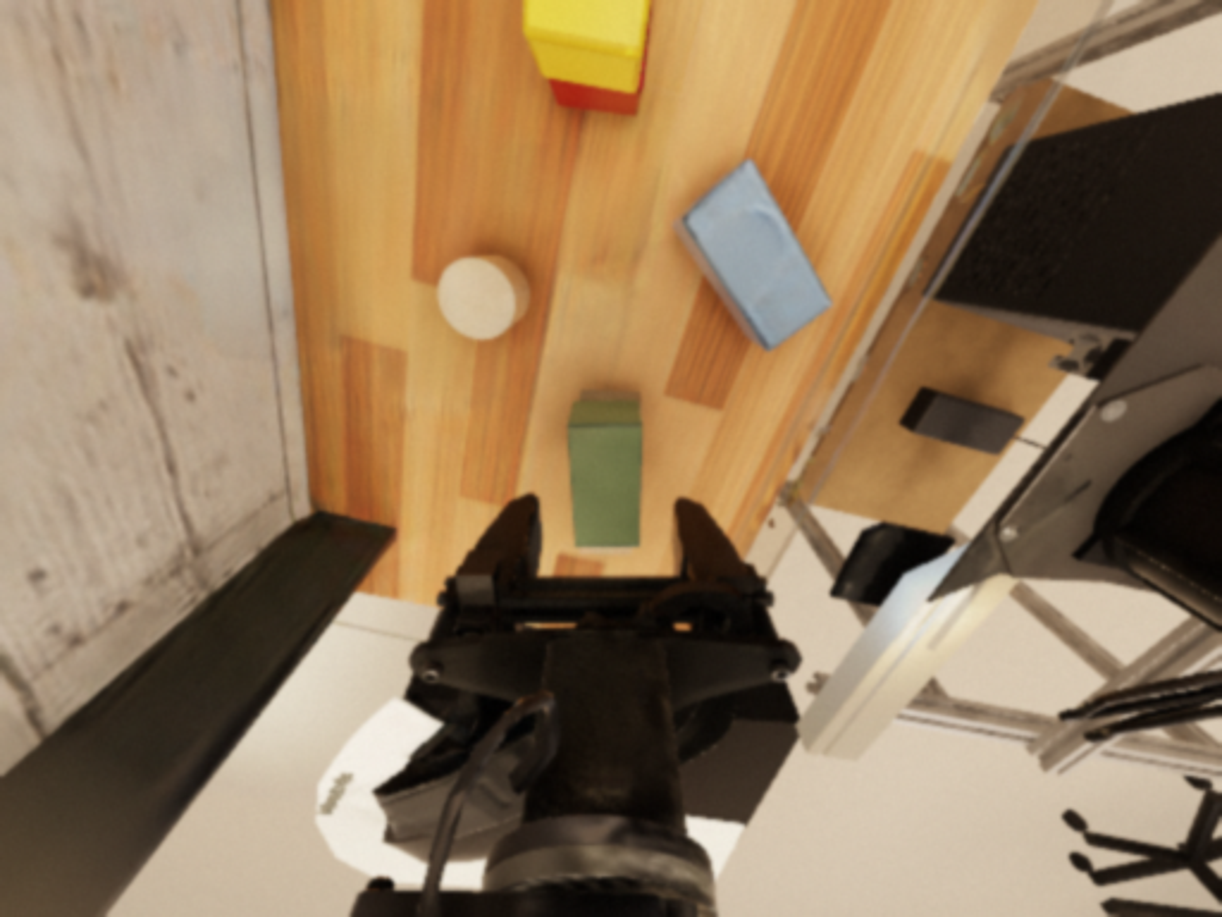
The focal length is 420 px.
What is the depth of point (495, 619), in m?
0.12
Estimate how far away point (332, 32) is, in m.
0.14
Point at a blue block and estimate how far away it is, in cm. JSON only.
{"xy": [750, 247], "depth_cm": 14.5}
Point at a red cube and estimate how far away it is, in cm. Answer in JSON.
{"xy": [585, 94], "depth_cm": 13.5}
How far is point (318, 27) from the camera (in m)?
0.14
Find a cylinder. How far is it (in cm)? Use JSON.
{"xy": [466, 302], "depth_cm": 15.4}
